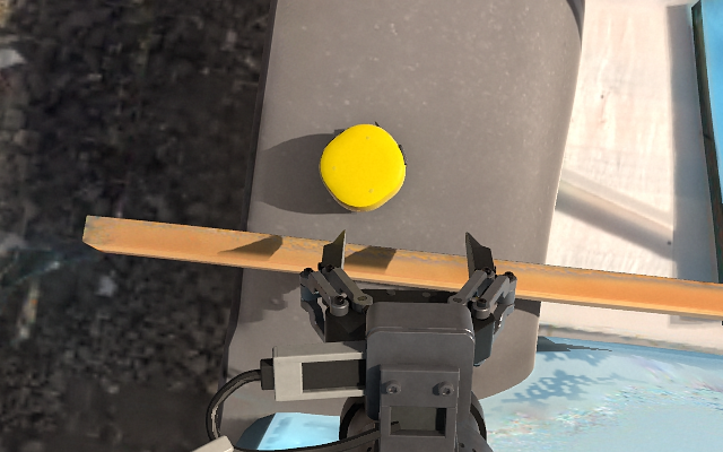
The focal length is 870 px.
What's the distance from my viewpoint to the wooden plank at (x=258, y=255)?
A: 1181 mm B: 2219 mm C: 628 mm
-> C
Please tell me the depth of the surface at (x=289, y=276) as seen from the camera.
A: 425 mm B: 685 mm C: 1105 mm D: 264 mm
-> B
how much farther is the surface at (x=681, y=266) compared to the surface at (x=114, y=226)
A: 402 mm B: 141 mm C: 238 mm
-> A
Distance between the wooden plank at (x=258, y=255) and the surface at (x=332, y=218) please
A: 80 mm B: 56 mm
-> A
